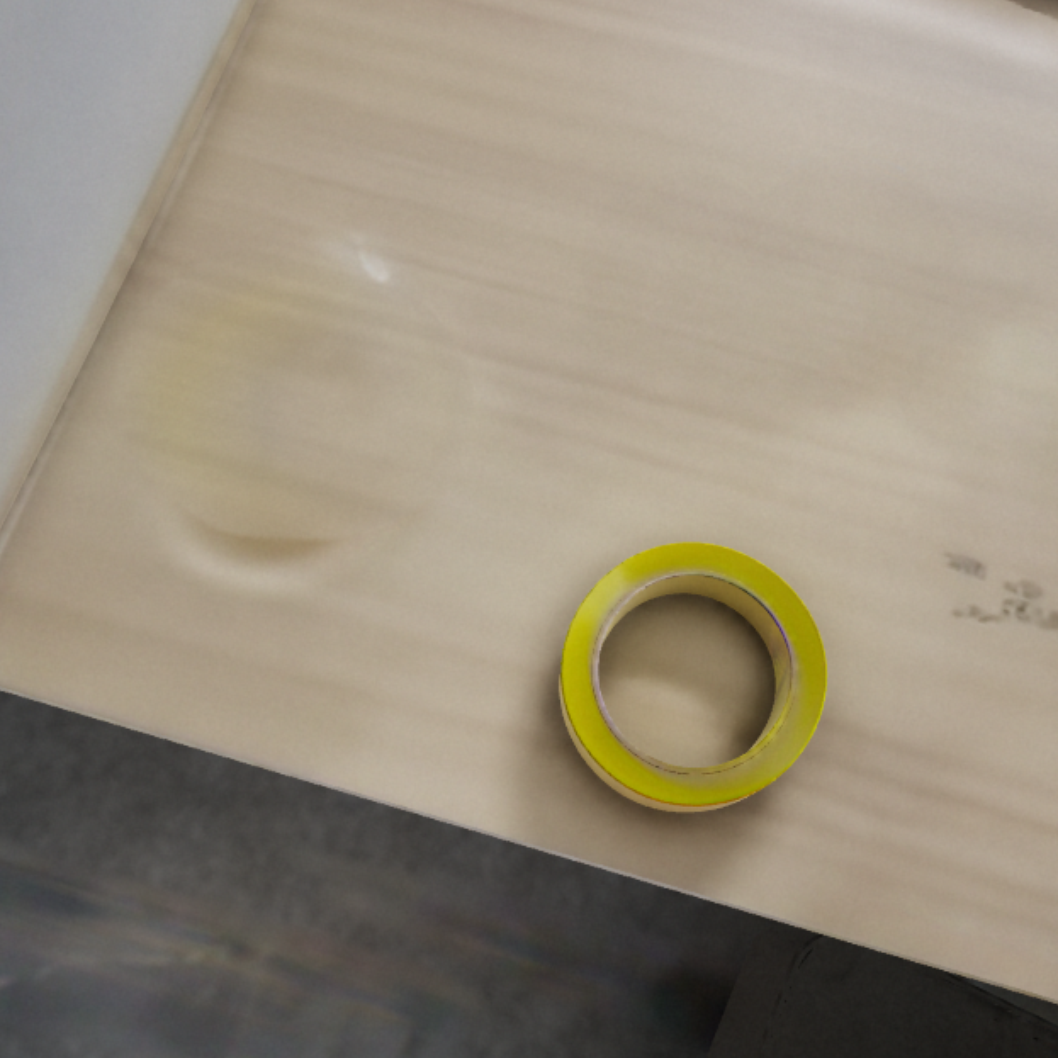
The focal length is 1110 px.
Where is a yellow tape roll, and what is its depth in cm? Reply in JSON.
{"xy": [792, 642], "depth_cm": 44.5}
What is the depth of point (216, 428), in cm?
50.1
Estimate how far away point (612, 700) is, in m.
0.469
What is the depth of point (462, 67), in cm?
56.2
